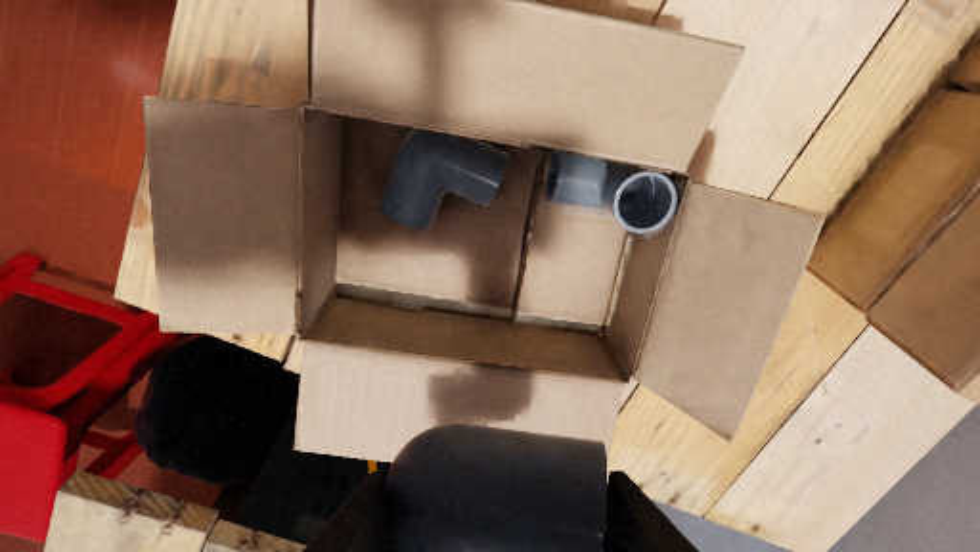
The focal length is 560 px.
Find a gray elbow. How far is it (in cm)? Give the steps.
Location: (416, 175)
Opposite edges: (394, 165), (489, 201)
Apparent size = √((489 - 394)² + (201 - 165)²) = 102 px
Actual size ≈ 4.5 cm
Distance = focal length × actual size / apparent size = 560 × 4.5 / 102 = 24.7 cm
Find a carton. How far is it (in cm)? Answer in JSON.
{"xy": [877, 244], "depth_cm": 25.5}
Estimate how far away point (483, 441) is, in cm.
11.5
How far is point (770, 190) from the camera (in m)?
0.28
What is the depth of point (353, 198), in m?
0.28
